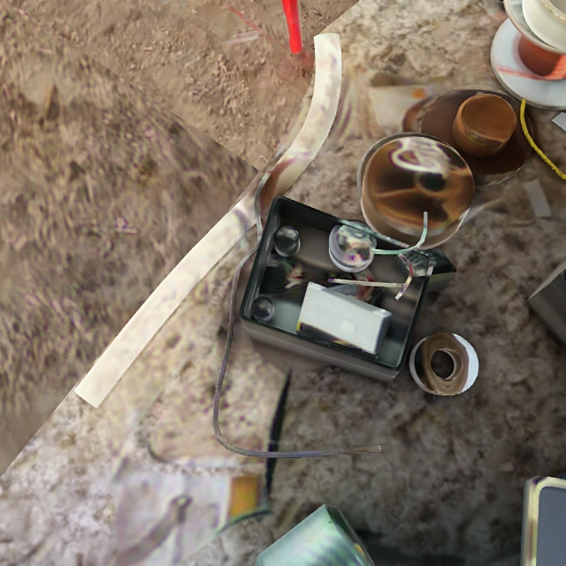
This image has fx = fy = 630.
Prompt: Camera distance of the tape roll near [423, 377]?
Response: 52.6 cm

Prompt: How far is the copper wire spool near [535, 71] from the spot at [394, 333]?
Response: 31.0 cm

Prompt: Compute the depth of the copper wire spool near [535, 71] in camera coordinates.
Response: 62.4 cm

Prompt: So is the spot at [256, 319] further from the camera than 20 cm, would you say? True or false?
Response: true

Prompt: Report the depth value at the spot at [352, 286].
Response: 54.7 cm

Prompt: how far away is the spot at [317, 332] from the tape roll near [423, 377]
Response: 9.8 cm

Prompt: How far from the spot at [477, 141] is the spot at [315, 325]?
Response: 24.0 cm

Prompt: Give me the depth of the spot at [477, 141].
Response: 58.9 cm

